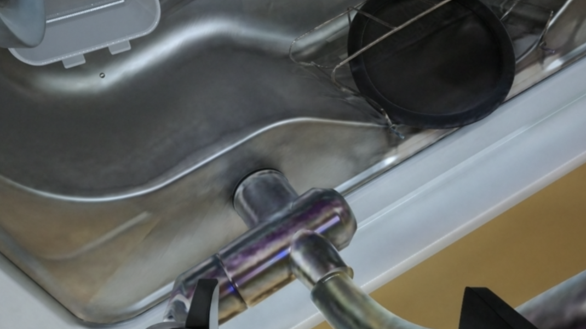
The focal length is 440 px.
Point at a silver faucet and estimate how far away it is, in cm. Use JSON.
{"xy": [281, 238], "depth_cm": 31.4}
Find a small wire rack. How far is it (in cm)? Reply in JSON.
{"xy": [351, 92], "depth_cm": 41.6}
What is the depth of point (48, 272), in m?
0.344
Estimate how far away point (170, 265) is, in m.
0.396
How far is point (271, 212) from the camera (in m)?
0.329
